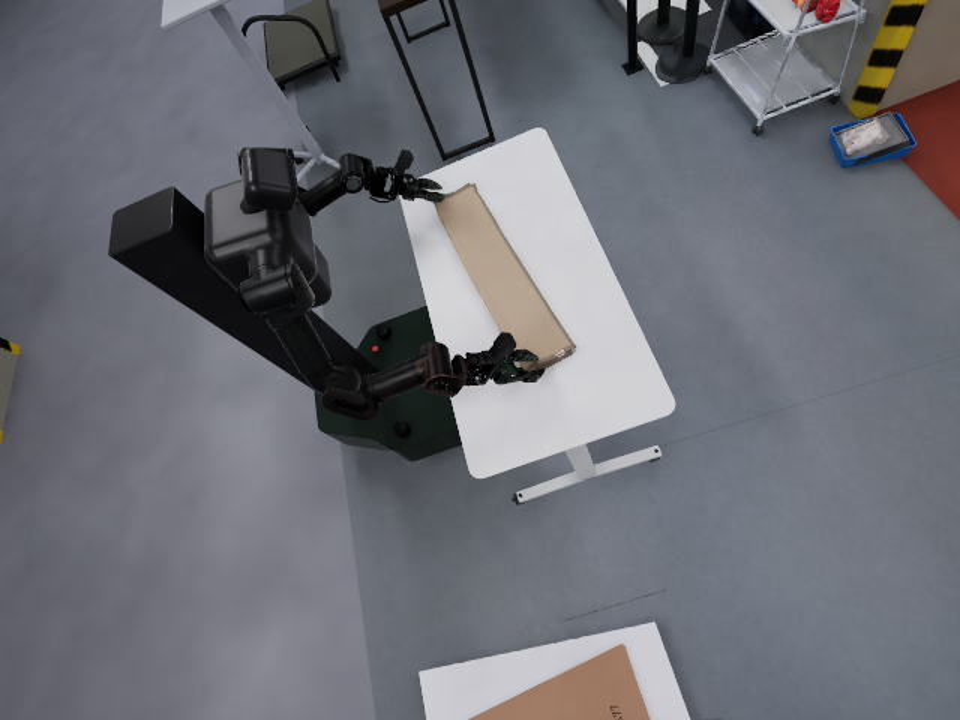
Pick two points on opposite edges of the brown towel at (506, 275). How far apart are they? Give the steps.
Actual size ≈ 17.4 cm
Edges: (478, 293), (523, 265)
Size in pixels = √((523 - 478)² + (293 - 265)²) = 53 px
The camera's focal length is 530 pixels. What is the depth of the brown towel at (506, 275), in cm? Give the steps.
Distance = focal length · actual size / size in pixels = 530 · 17.4 / 53 = 174.0 cm
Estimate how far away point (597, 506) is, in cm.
212.3
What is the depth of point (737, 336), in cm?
226.9
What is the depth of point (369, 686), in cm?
205.8
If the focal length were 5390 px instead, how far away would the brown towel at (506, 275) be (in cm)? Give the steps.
Distance = focal length · actual size / size in pixels = 5390 · 17.4 / 53 = 1769.5 cm
